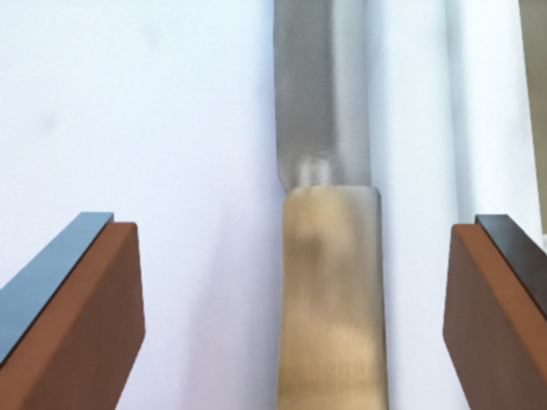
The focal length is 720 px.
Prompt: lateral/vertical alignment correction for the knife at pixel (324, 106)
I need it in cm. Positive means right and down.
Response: 0.7, -0.2

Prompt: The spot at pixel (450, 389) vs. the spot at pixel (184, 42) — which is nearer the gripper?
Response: spot at pixel (450, 389)

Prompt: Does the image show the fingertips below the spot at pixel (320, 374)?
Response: no

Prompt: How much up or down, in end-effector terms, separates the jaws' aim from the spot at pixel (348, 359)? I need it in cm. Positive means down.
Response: 4.1

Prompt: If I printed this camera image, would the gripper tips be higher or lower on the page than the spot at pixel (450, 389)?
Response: higher

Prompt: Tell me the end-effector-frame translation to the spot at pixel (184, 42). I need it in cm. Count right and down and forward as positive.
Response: -3.0, -1.6, 11.9

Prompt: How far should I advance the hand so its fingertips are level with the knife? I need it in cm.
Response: 9.8

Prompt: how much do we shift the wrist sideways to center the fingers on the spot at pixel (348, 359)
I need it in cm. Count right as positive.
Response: 1.1

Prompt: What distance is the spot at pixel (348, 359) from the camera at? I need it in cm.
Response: 14.7

